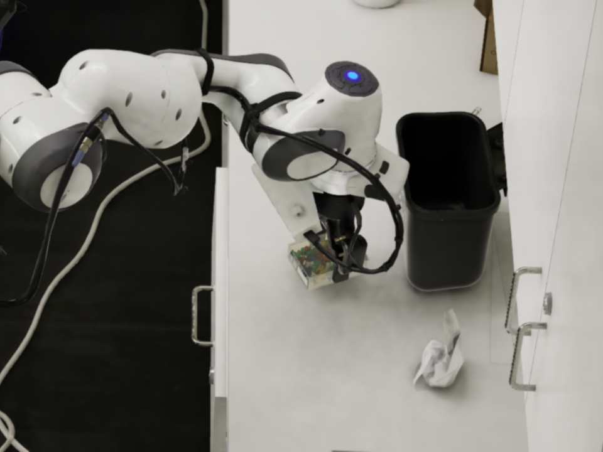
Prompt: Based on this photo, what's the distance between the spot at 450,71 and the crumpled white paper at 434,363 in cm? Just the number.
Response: 60

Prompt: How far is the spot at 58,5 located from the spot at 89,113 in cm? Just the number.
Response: 217

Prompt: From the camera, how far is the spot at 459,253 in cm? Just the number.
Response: 428

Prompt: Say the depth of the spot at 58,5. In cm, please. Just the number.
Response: 596

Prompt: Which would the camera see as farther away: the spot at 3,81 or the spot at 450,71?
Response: spot at 450,71

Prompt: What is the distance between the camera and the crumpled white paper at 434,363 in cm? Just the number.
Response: 420

